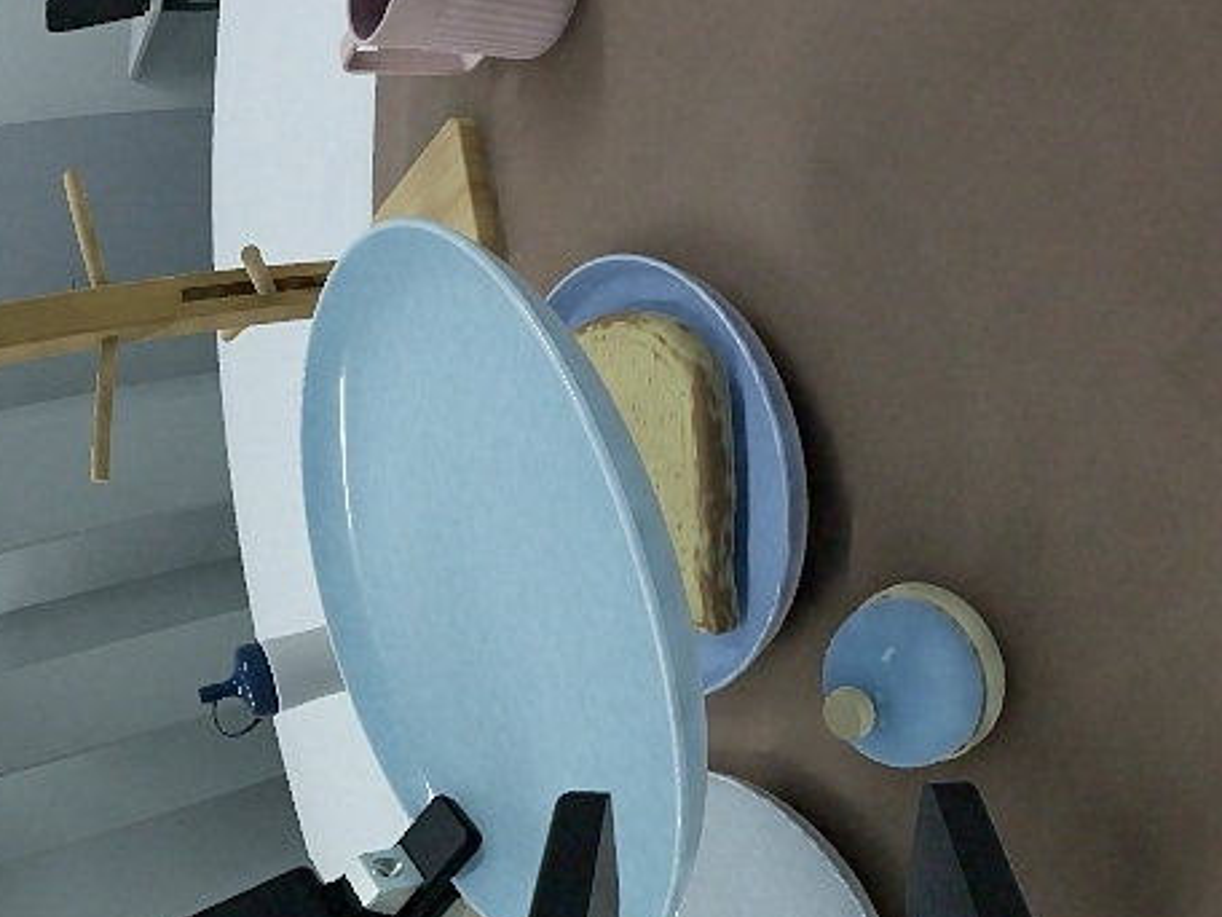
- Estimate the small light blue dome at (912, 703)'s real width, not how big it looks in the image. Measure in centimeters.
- Approx. 6.2 centimeters.
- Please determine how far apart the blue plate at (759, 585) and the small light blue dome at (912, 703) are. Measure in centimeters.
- Approx. 10.1 centimeters.
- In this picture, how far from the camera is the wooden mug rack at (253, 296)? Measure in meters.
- Approx. 0.421 meters.
